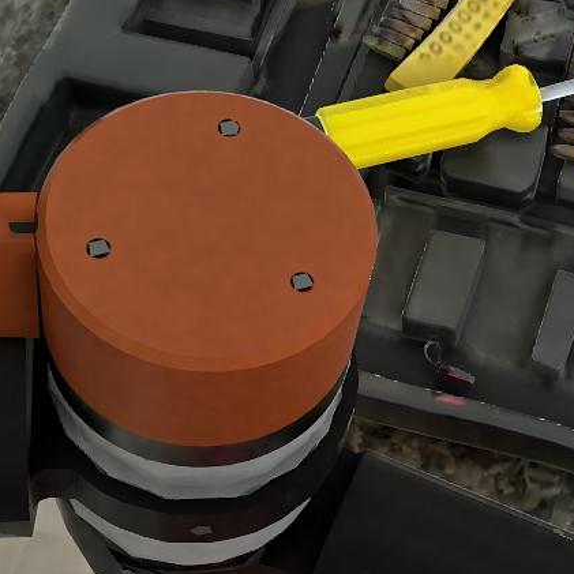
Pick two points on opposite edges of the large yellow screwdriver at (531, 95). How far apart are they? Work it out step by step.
Physical span ≈ 2.4 cm
Opposite edges: (525, 68), (538, 125)
Span in the image = √((538 - 525)² + (125 - 68)²) = 58 px
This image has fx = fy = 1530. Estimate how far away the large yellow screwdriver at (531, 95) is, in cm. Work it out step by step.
Distance = focal length · physical span / span in the image = 1530 · 2.4 / 58 = 63.3 cm
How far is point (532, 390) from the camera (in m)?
0.598
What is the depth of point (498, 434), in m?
0.568
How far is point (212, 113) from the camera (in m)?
0.323
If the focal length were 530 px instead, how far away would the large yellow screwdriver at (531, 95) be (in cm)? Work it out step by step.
Distance = focal length · physical span / span in the image = 530 · 2.4 / 58 = 21.9 cm
